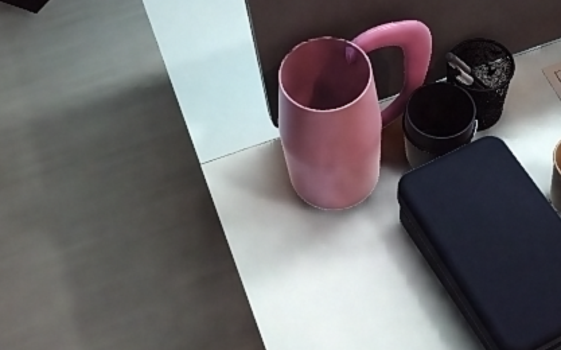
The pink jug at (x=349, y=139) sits 35.2 inches from the camera.
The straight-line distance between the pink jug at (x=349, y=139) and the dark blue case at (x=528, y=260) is 9.7 inches.
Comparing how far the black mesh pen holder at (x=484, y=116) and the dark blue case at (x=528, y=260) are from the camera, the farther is the black mesh pen holder.
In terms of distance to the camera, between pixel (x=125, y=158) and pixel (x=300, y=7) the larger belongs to pixel (x=125, y=158).
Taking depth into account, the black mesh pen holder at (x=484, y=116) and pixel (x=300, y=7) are 13.4 inches apart.
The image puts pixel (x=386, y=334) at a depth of 36.9 inches.
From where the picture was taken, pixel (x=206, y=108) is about 44.9 inches away.
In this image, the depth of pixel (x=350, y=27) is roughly 37.1 inches.
